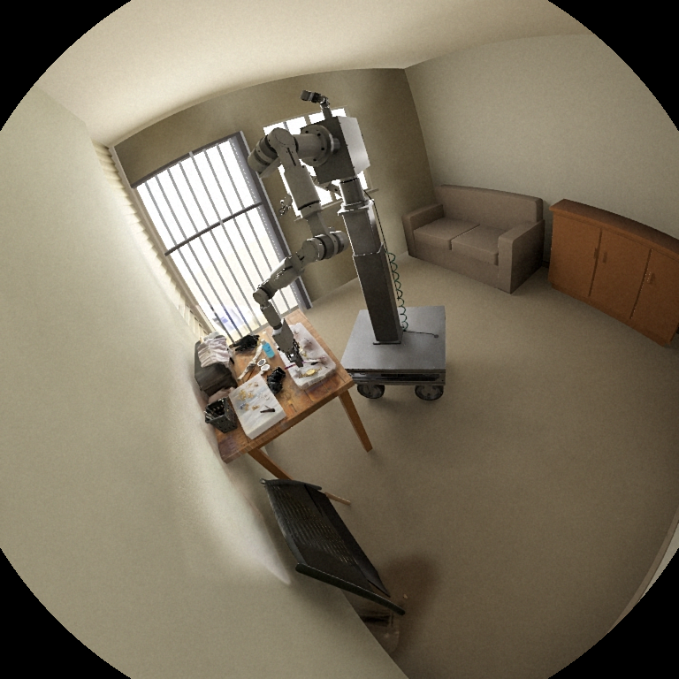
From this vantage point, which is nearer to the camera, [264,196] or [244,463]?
[244,463]

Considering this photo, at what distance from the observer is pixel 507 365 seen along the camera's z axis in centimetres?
169.7

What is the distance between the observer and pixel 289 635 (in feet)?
1.346

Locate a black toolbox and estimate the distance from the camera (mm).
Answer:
(209, 377), 1176 mm

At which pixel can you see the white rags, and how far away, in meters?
(216,354), 1.214 meters

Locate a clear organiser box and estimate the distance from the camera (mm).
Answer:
(247, 418), 1042 mm

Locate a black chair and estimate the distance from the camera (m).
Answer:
[325,538], 0.863 m

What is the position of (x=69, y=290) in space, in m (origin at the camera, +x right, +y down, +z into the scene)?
(-0.727, -0.132, 0.474)

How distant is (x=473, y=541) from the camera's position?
0.977m

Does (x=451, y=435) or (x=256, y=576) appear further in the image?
(x=451, y=435)

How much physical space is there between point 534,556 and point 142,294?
90.29 inches

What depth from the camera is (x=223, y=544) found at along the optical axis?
0.554 m

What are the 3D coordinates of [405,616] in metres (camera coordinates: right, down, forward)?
(0.306, 1.289, 0.781)

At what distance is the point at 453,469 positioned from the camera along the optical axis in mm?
1314

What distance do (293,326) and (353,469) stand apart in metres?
0.909

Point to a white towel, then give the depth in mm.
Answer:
[305,381], 1134 mm

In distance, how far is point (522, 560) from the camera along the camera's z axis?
0.799m

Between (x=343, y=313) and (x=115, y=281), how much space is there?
2.164 m

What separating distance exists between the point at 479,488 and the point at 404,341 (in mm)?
952

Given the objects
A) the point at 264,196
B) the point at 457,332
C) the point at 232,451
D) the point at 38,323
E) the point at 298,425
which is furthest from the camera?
the point at 264,196

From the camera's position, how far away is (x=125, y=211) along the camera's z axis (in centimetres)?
143.0

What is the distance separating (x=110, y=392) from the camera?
1.678 ft
